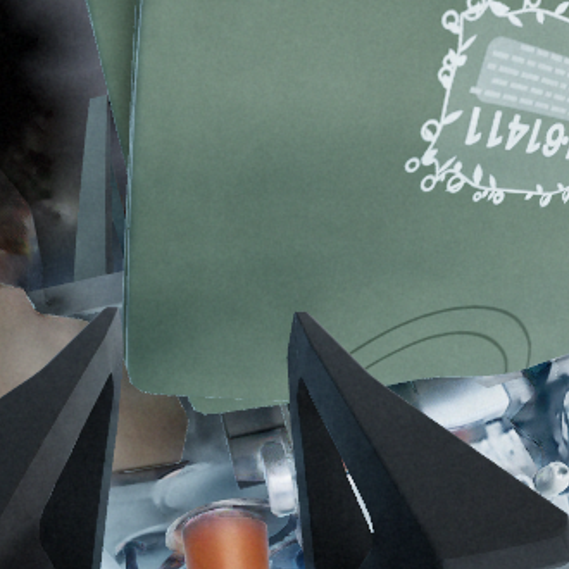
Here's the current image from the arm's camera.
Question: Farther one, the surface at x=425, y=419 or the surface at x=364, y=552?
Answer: That would be the surface at x=364, y=552.

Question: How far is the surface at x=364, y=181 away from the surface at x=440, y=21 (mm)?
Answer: 57 millimetres

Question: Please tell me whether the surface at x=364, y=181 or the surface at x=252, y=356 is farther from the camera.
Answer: The more distant is the surface at x=252, y=356.

